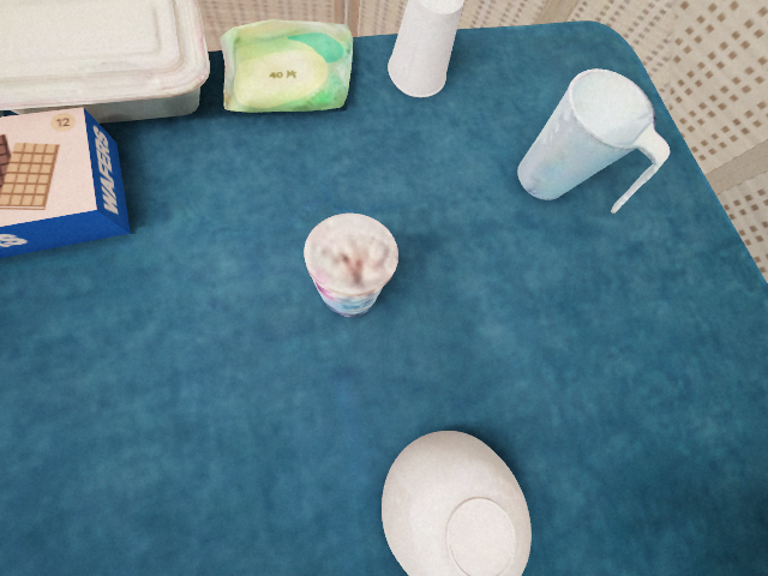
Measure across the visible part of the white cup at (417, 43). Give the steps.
True span ≈ 5.9 cm
Endpoints: (397, 39), (451, 51)
Span in pixels = √((451 - 397)² + (51 - 39)²) = 55 px
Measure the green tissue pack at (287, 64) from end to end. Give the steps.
True span ≈ 13.1 cm
Endpoints: (225, 66), (351, 63)
Span in pixels = √((351 - 225)² + (66 - 63)²) = 126 px
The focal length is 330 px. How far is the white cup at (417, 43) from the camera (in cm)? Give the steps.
Depth = focal length · true span / span in pixels = 330 · 5.9 / 55 = 35.4 cm
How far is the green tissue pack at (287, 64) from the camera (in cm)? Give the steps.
Depth = focal length · true span / span in pixels = 330 · 13.1 / 126 = 34.3 cm
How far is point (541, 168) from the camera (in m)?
0.330
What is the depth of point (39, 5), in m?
0.277
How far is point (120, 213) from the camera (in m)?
0.286
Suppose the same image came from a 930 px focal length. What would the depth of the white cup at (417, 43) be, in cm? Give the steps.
Depth = focal length · true span / span in pixels = 930 · 5.9 / 55 = 99.8 cm
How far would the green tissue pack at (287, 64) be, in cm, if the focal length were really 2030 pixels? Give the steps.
Depth = focal length · true span / span in pixels = 2030 · 13.1 / 126 = 211.1 cm
